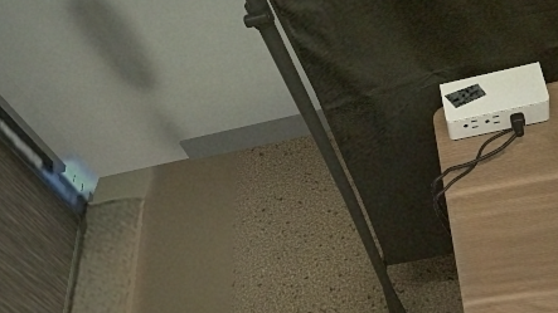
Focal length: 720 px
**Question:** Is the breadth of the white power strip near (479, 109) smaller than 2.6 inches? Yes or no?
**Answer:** No.

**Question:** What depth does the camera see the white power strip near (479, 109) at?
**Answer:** 39.7 inches.

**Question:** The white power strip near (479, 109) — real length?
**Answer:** 5.5 inches.

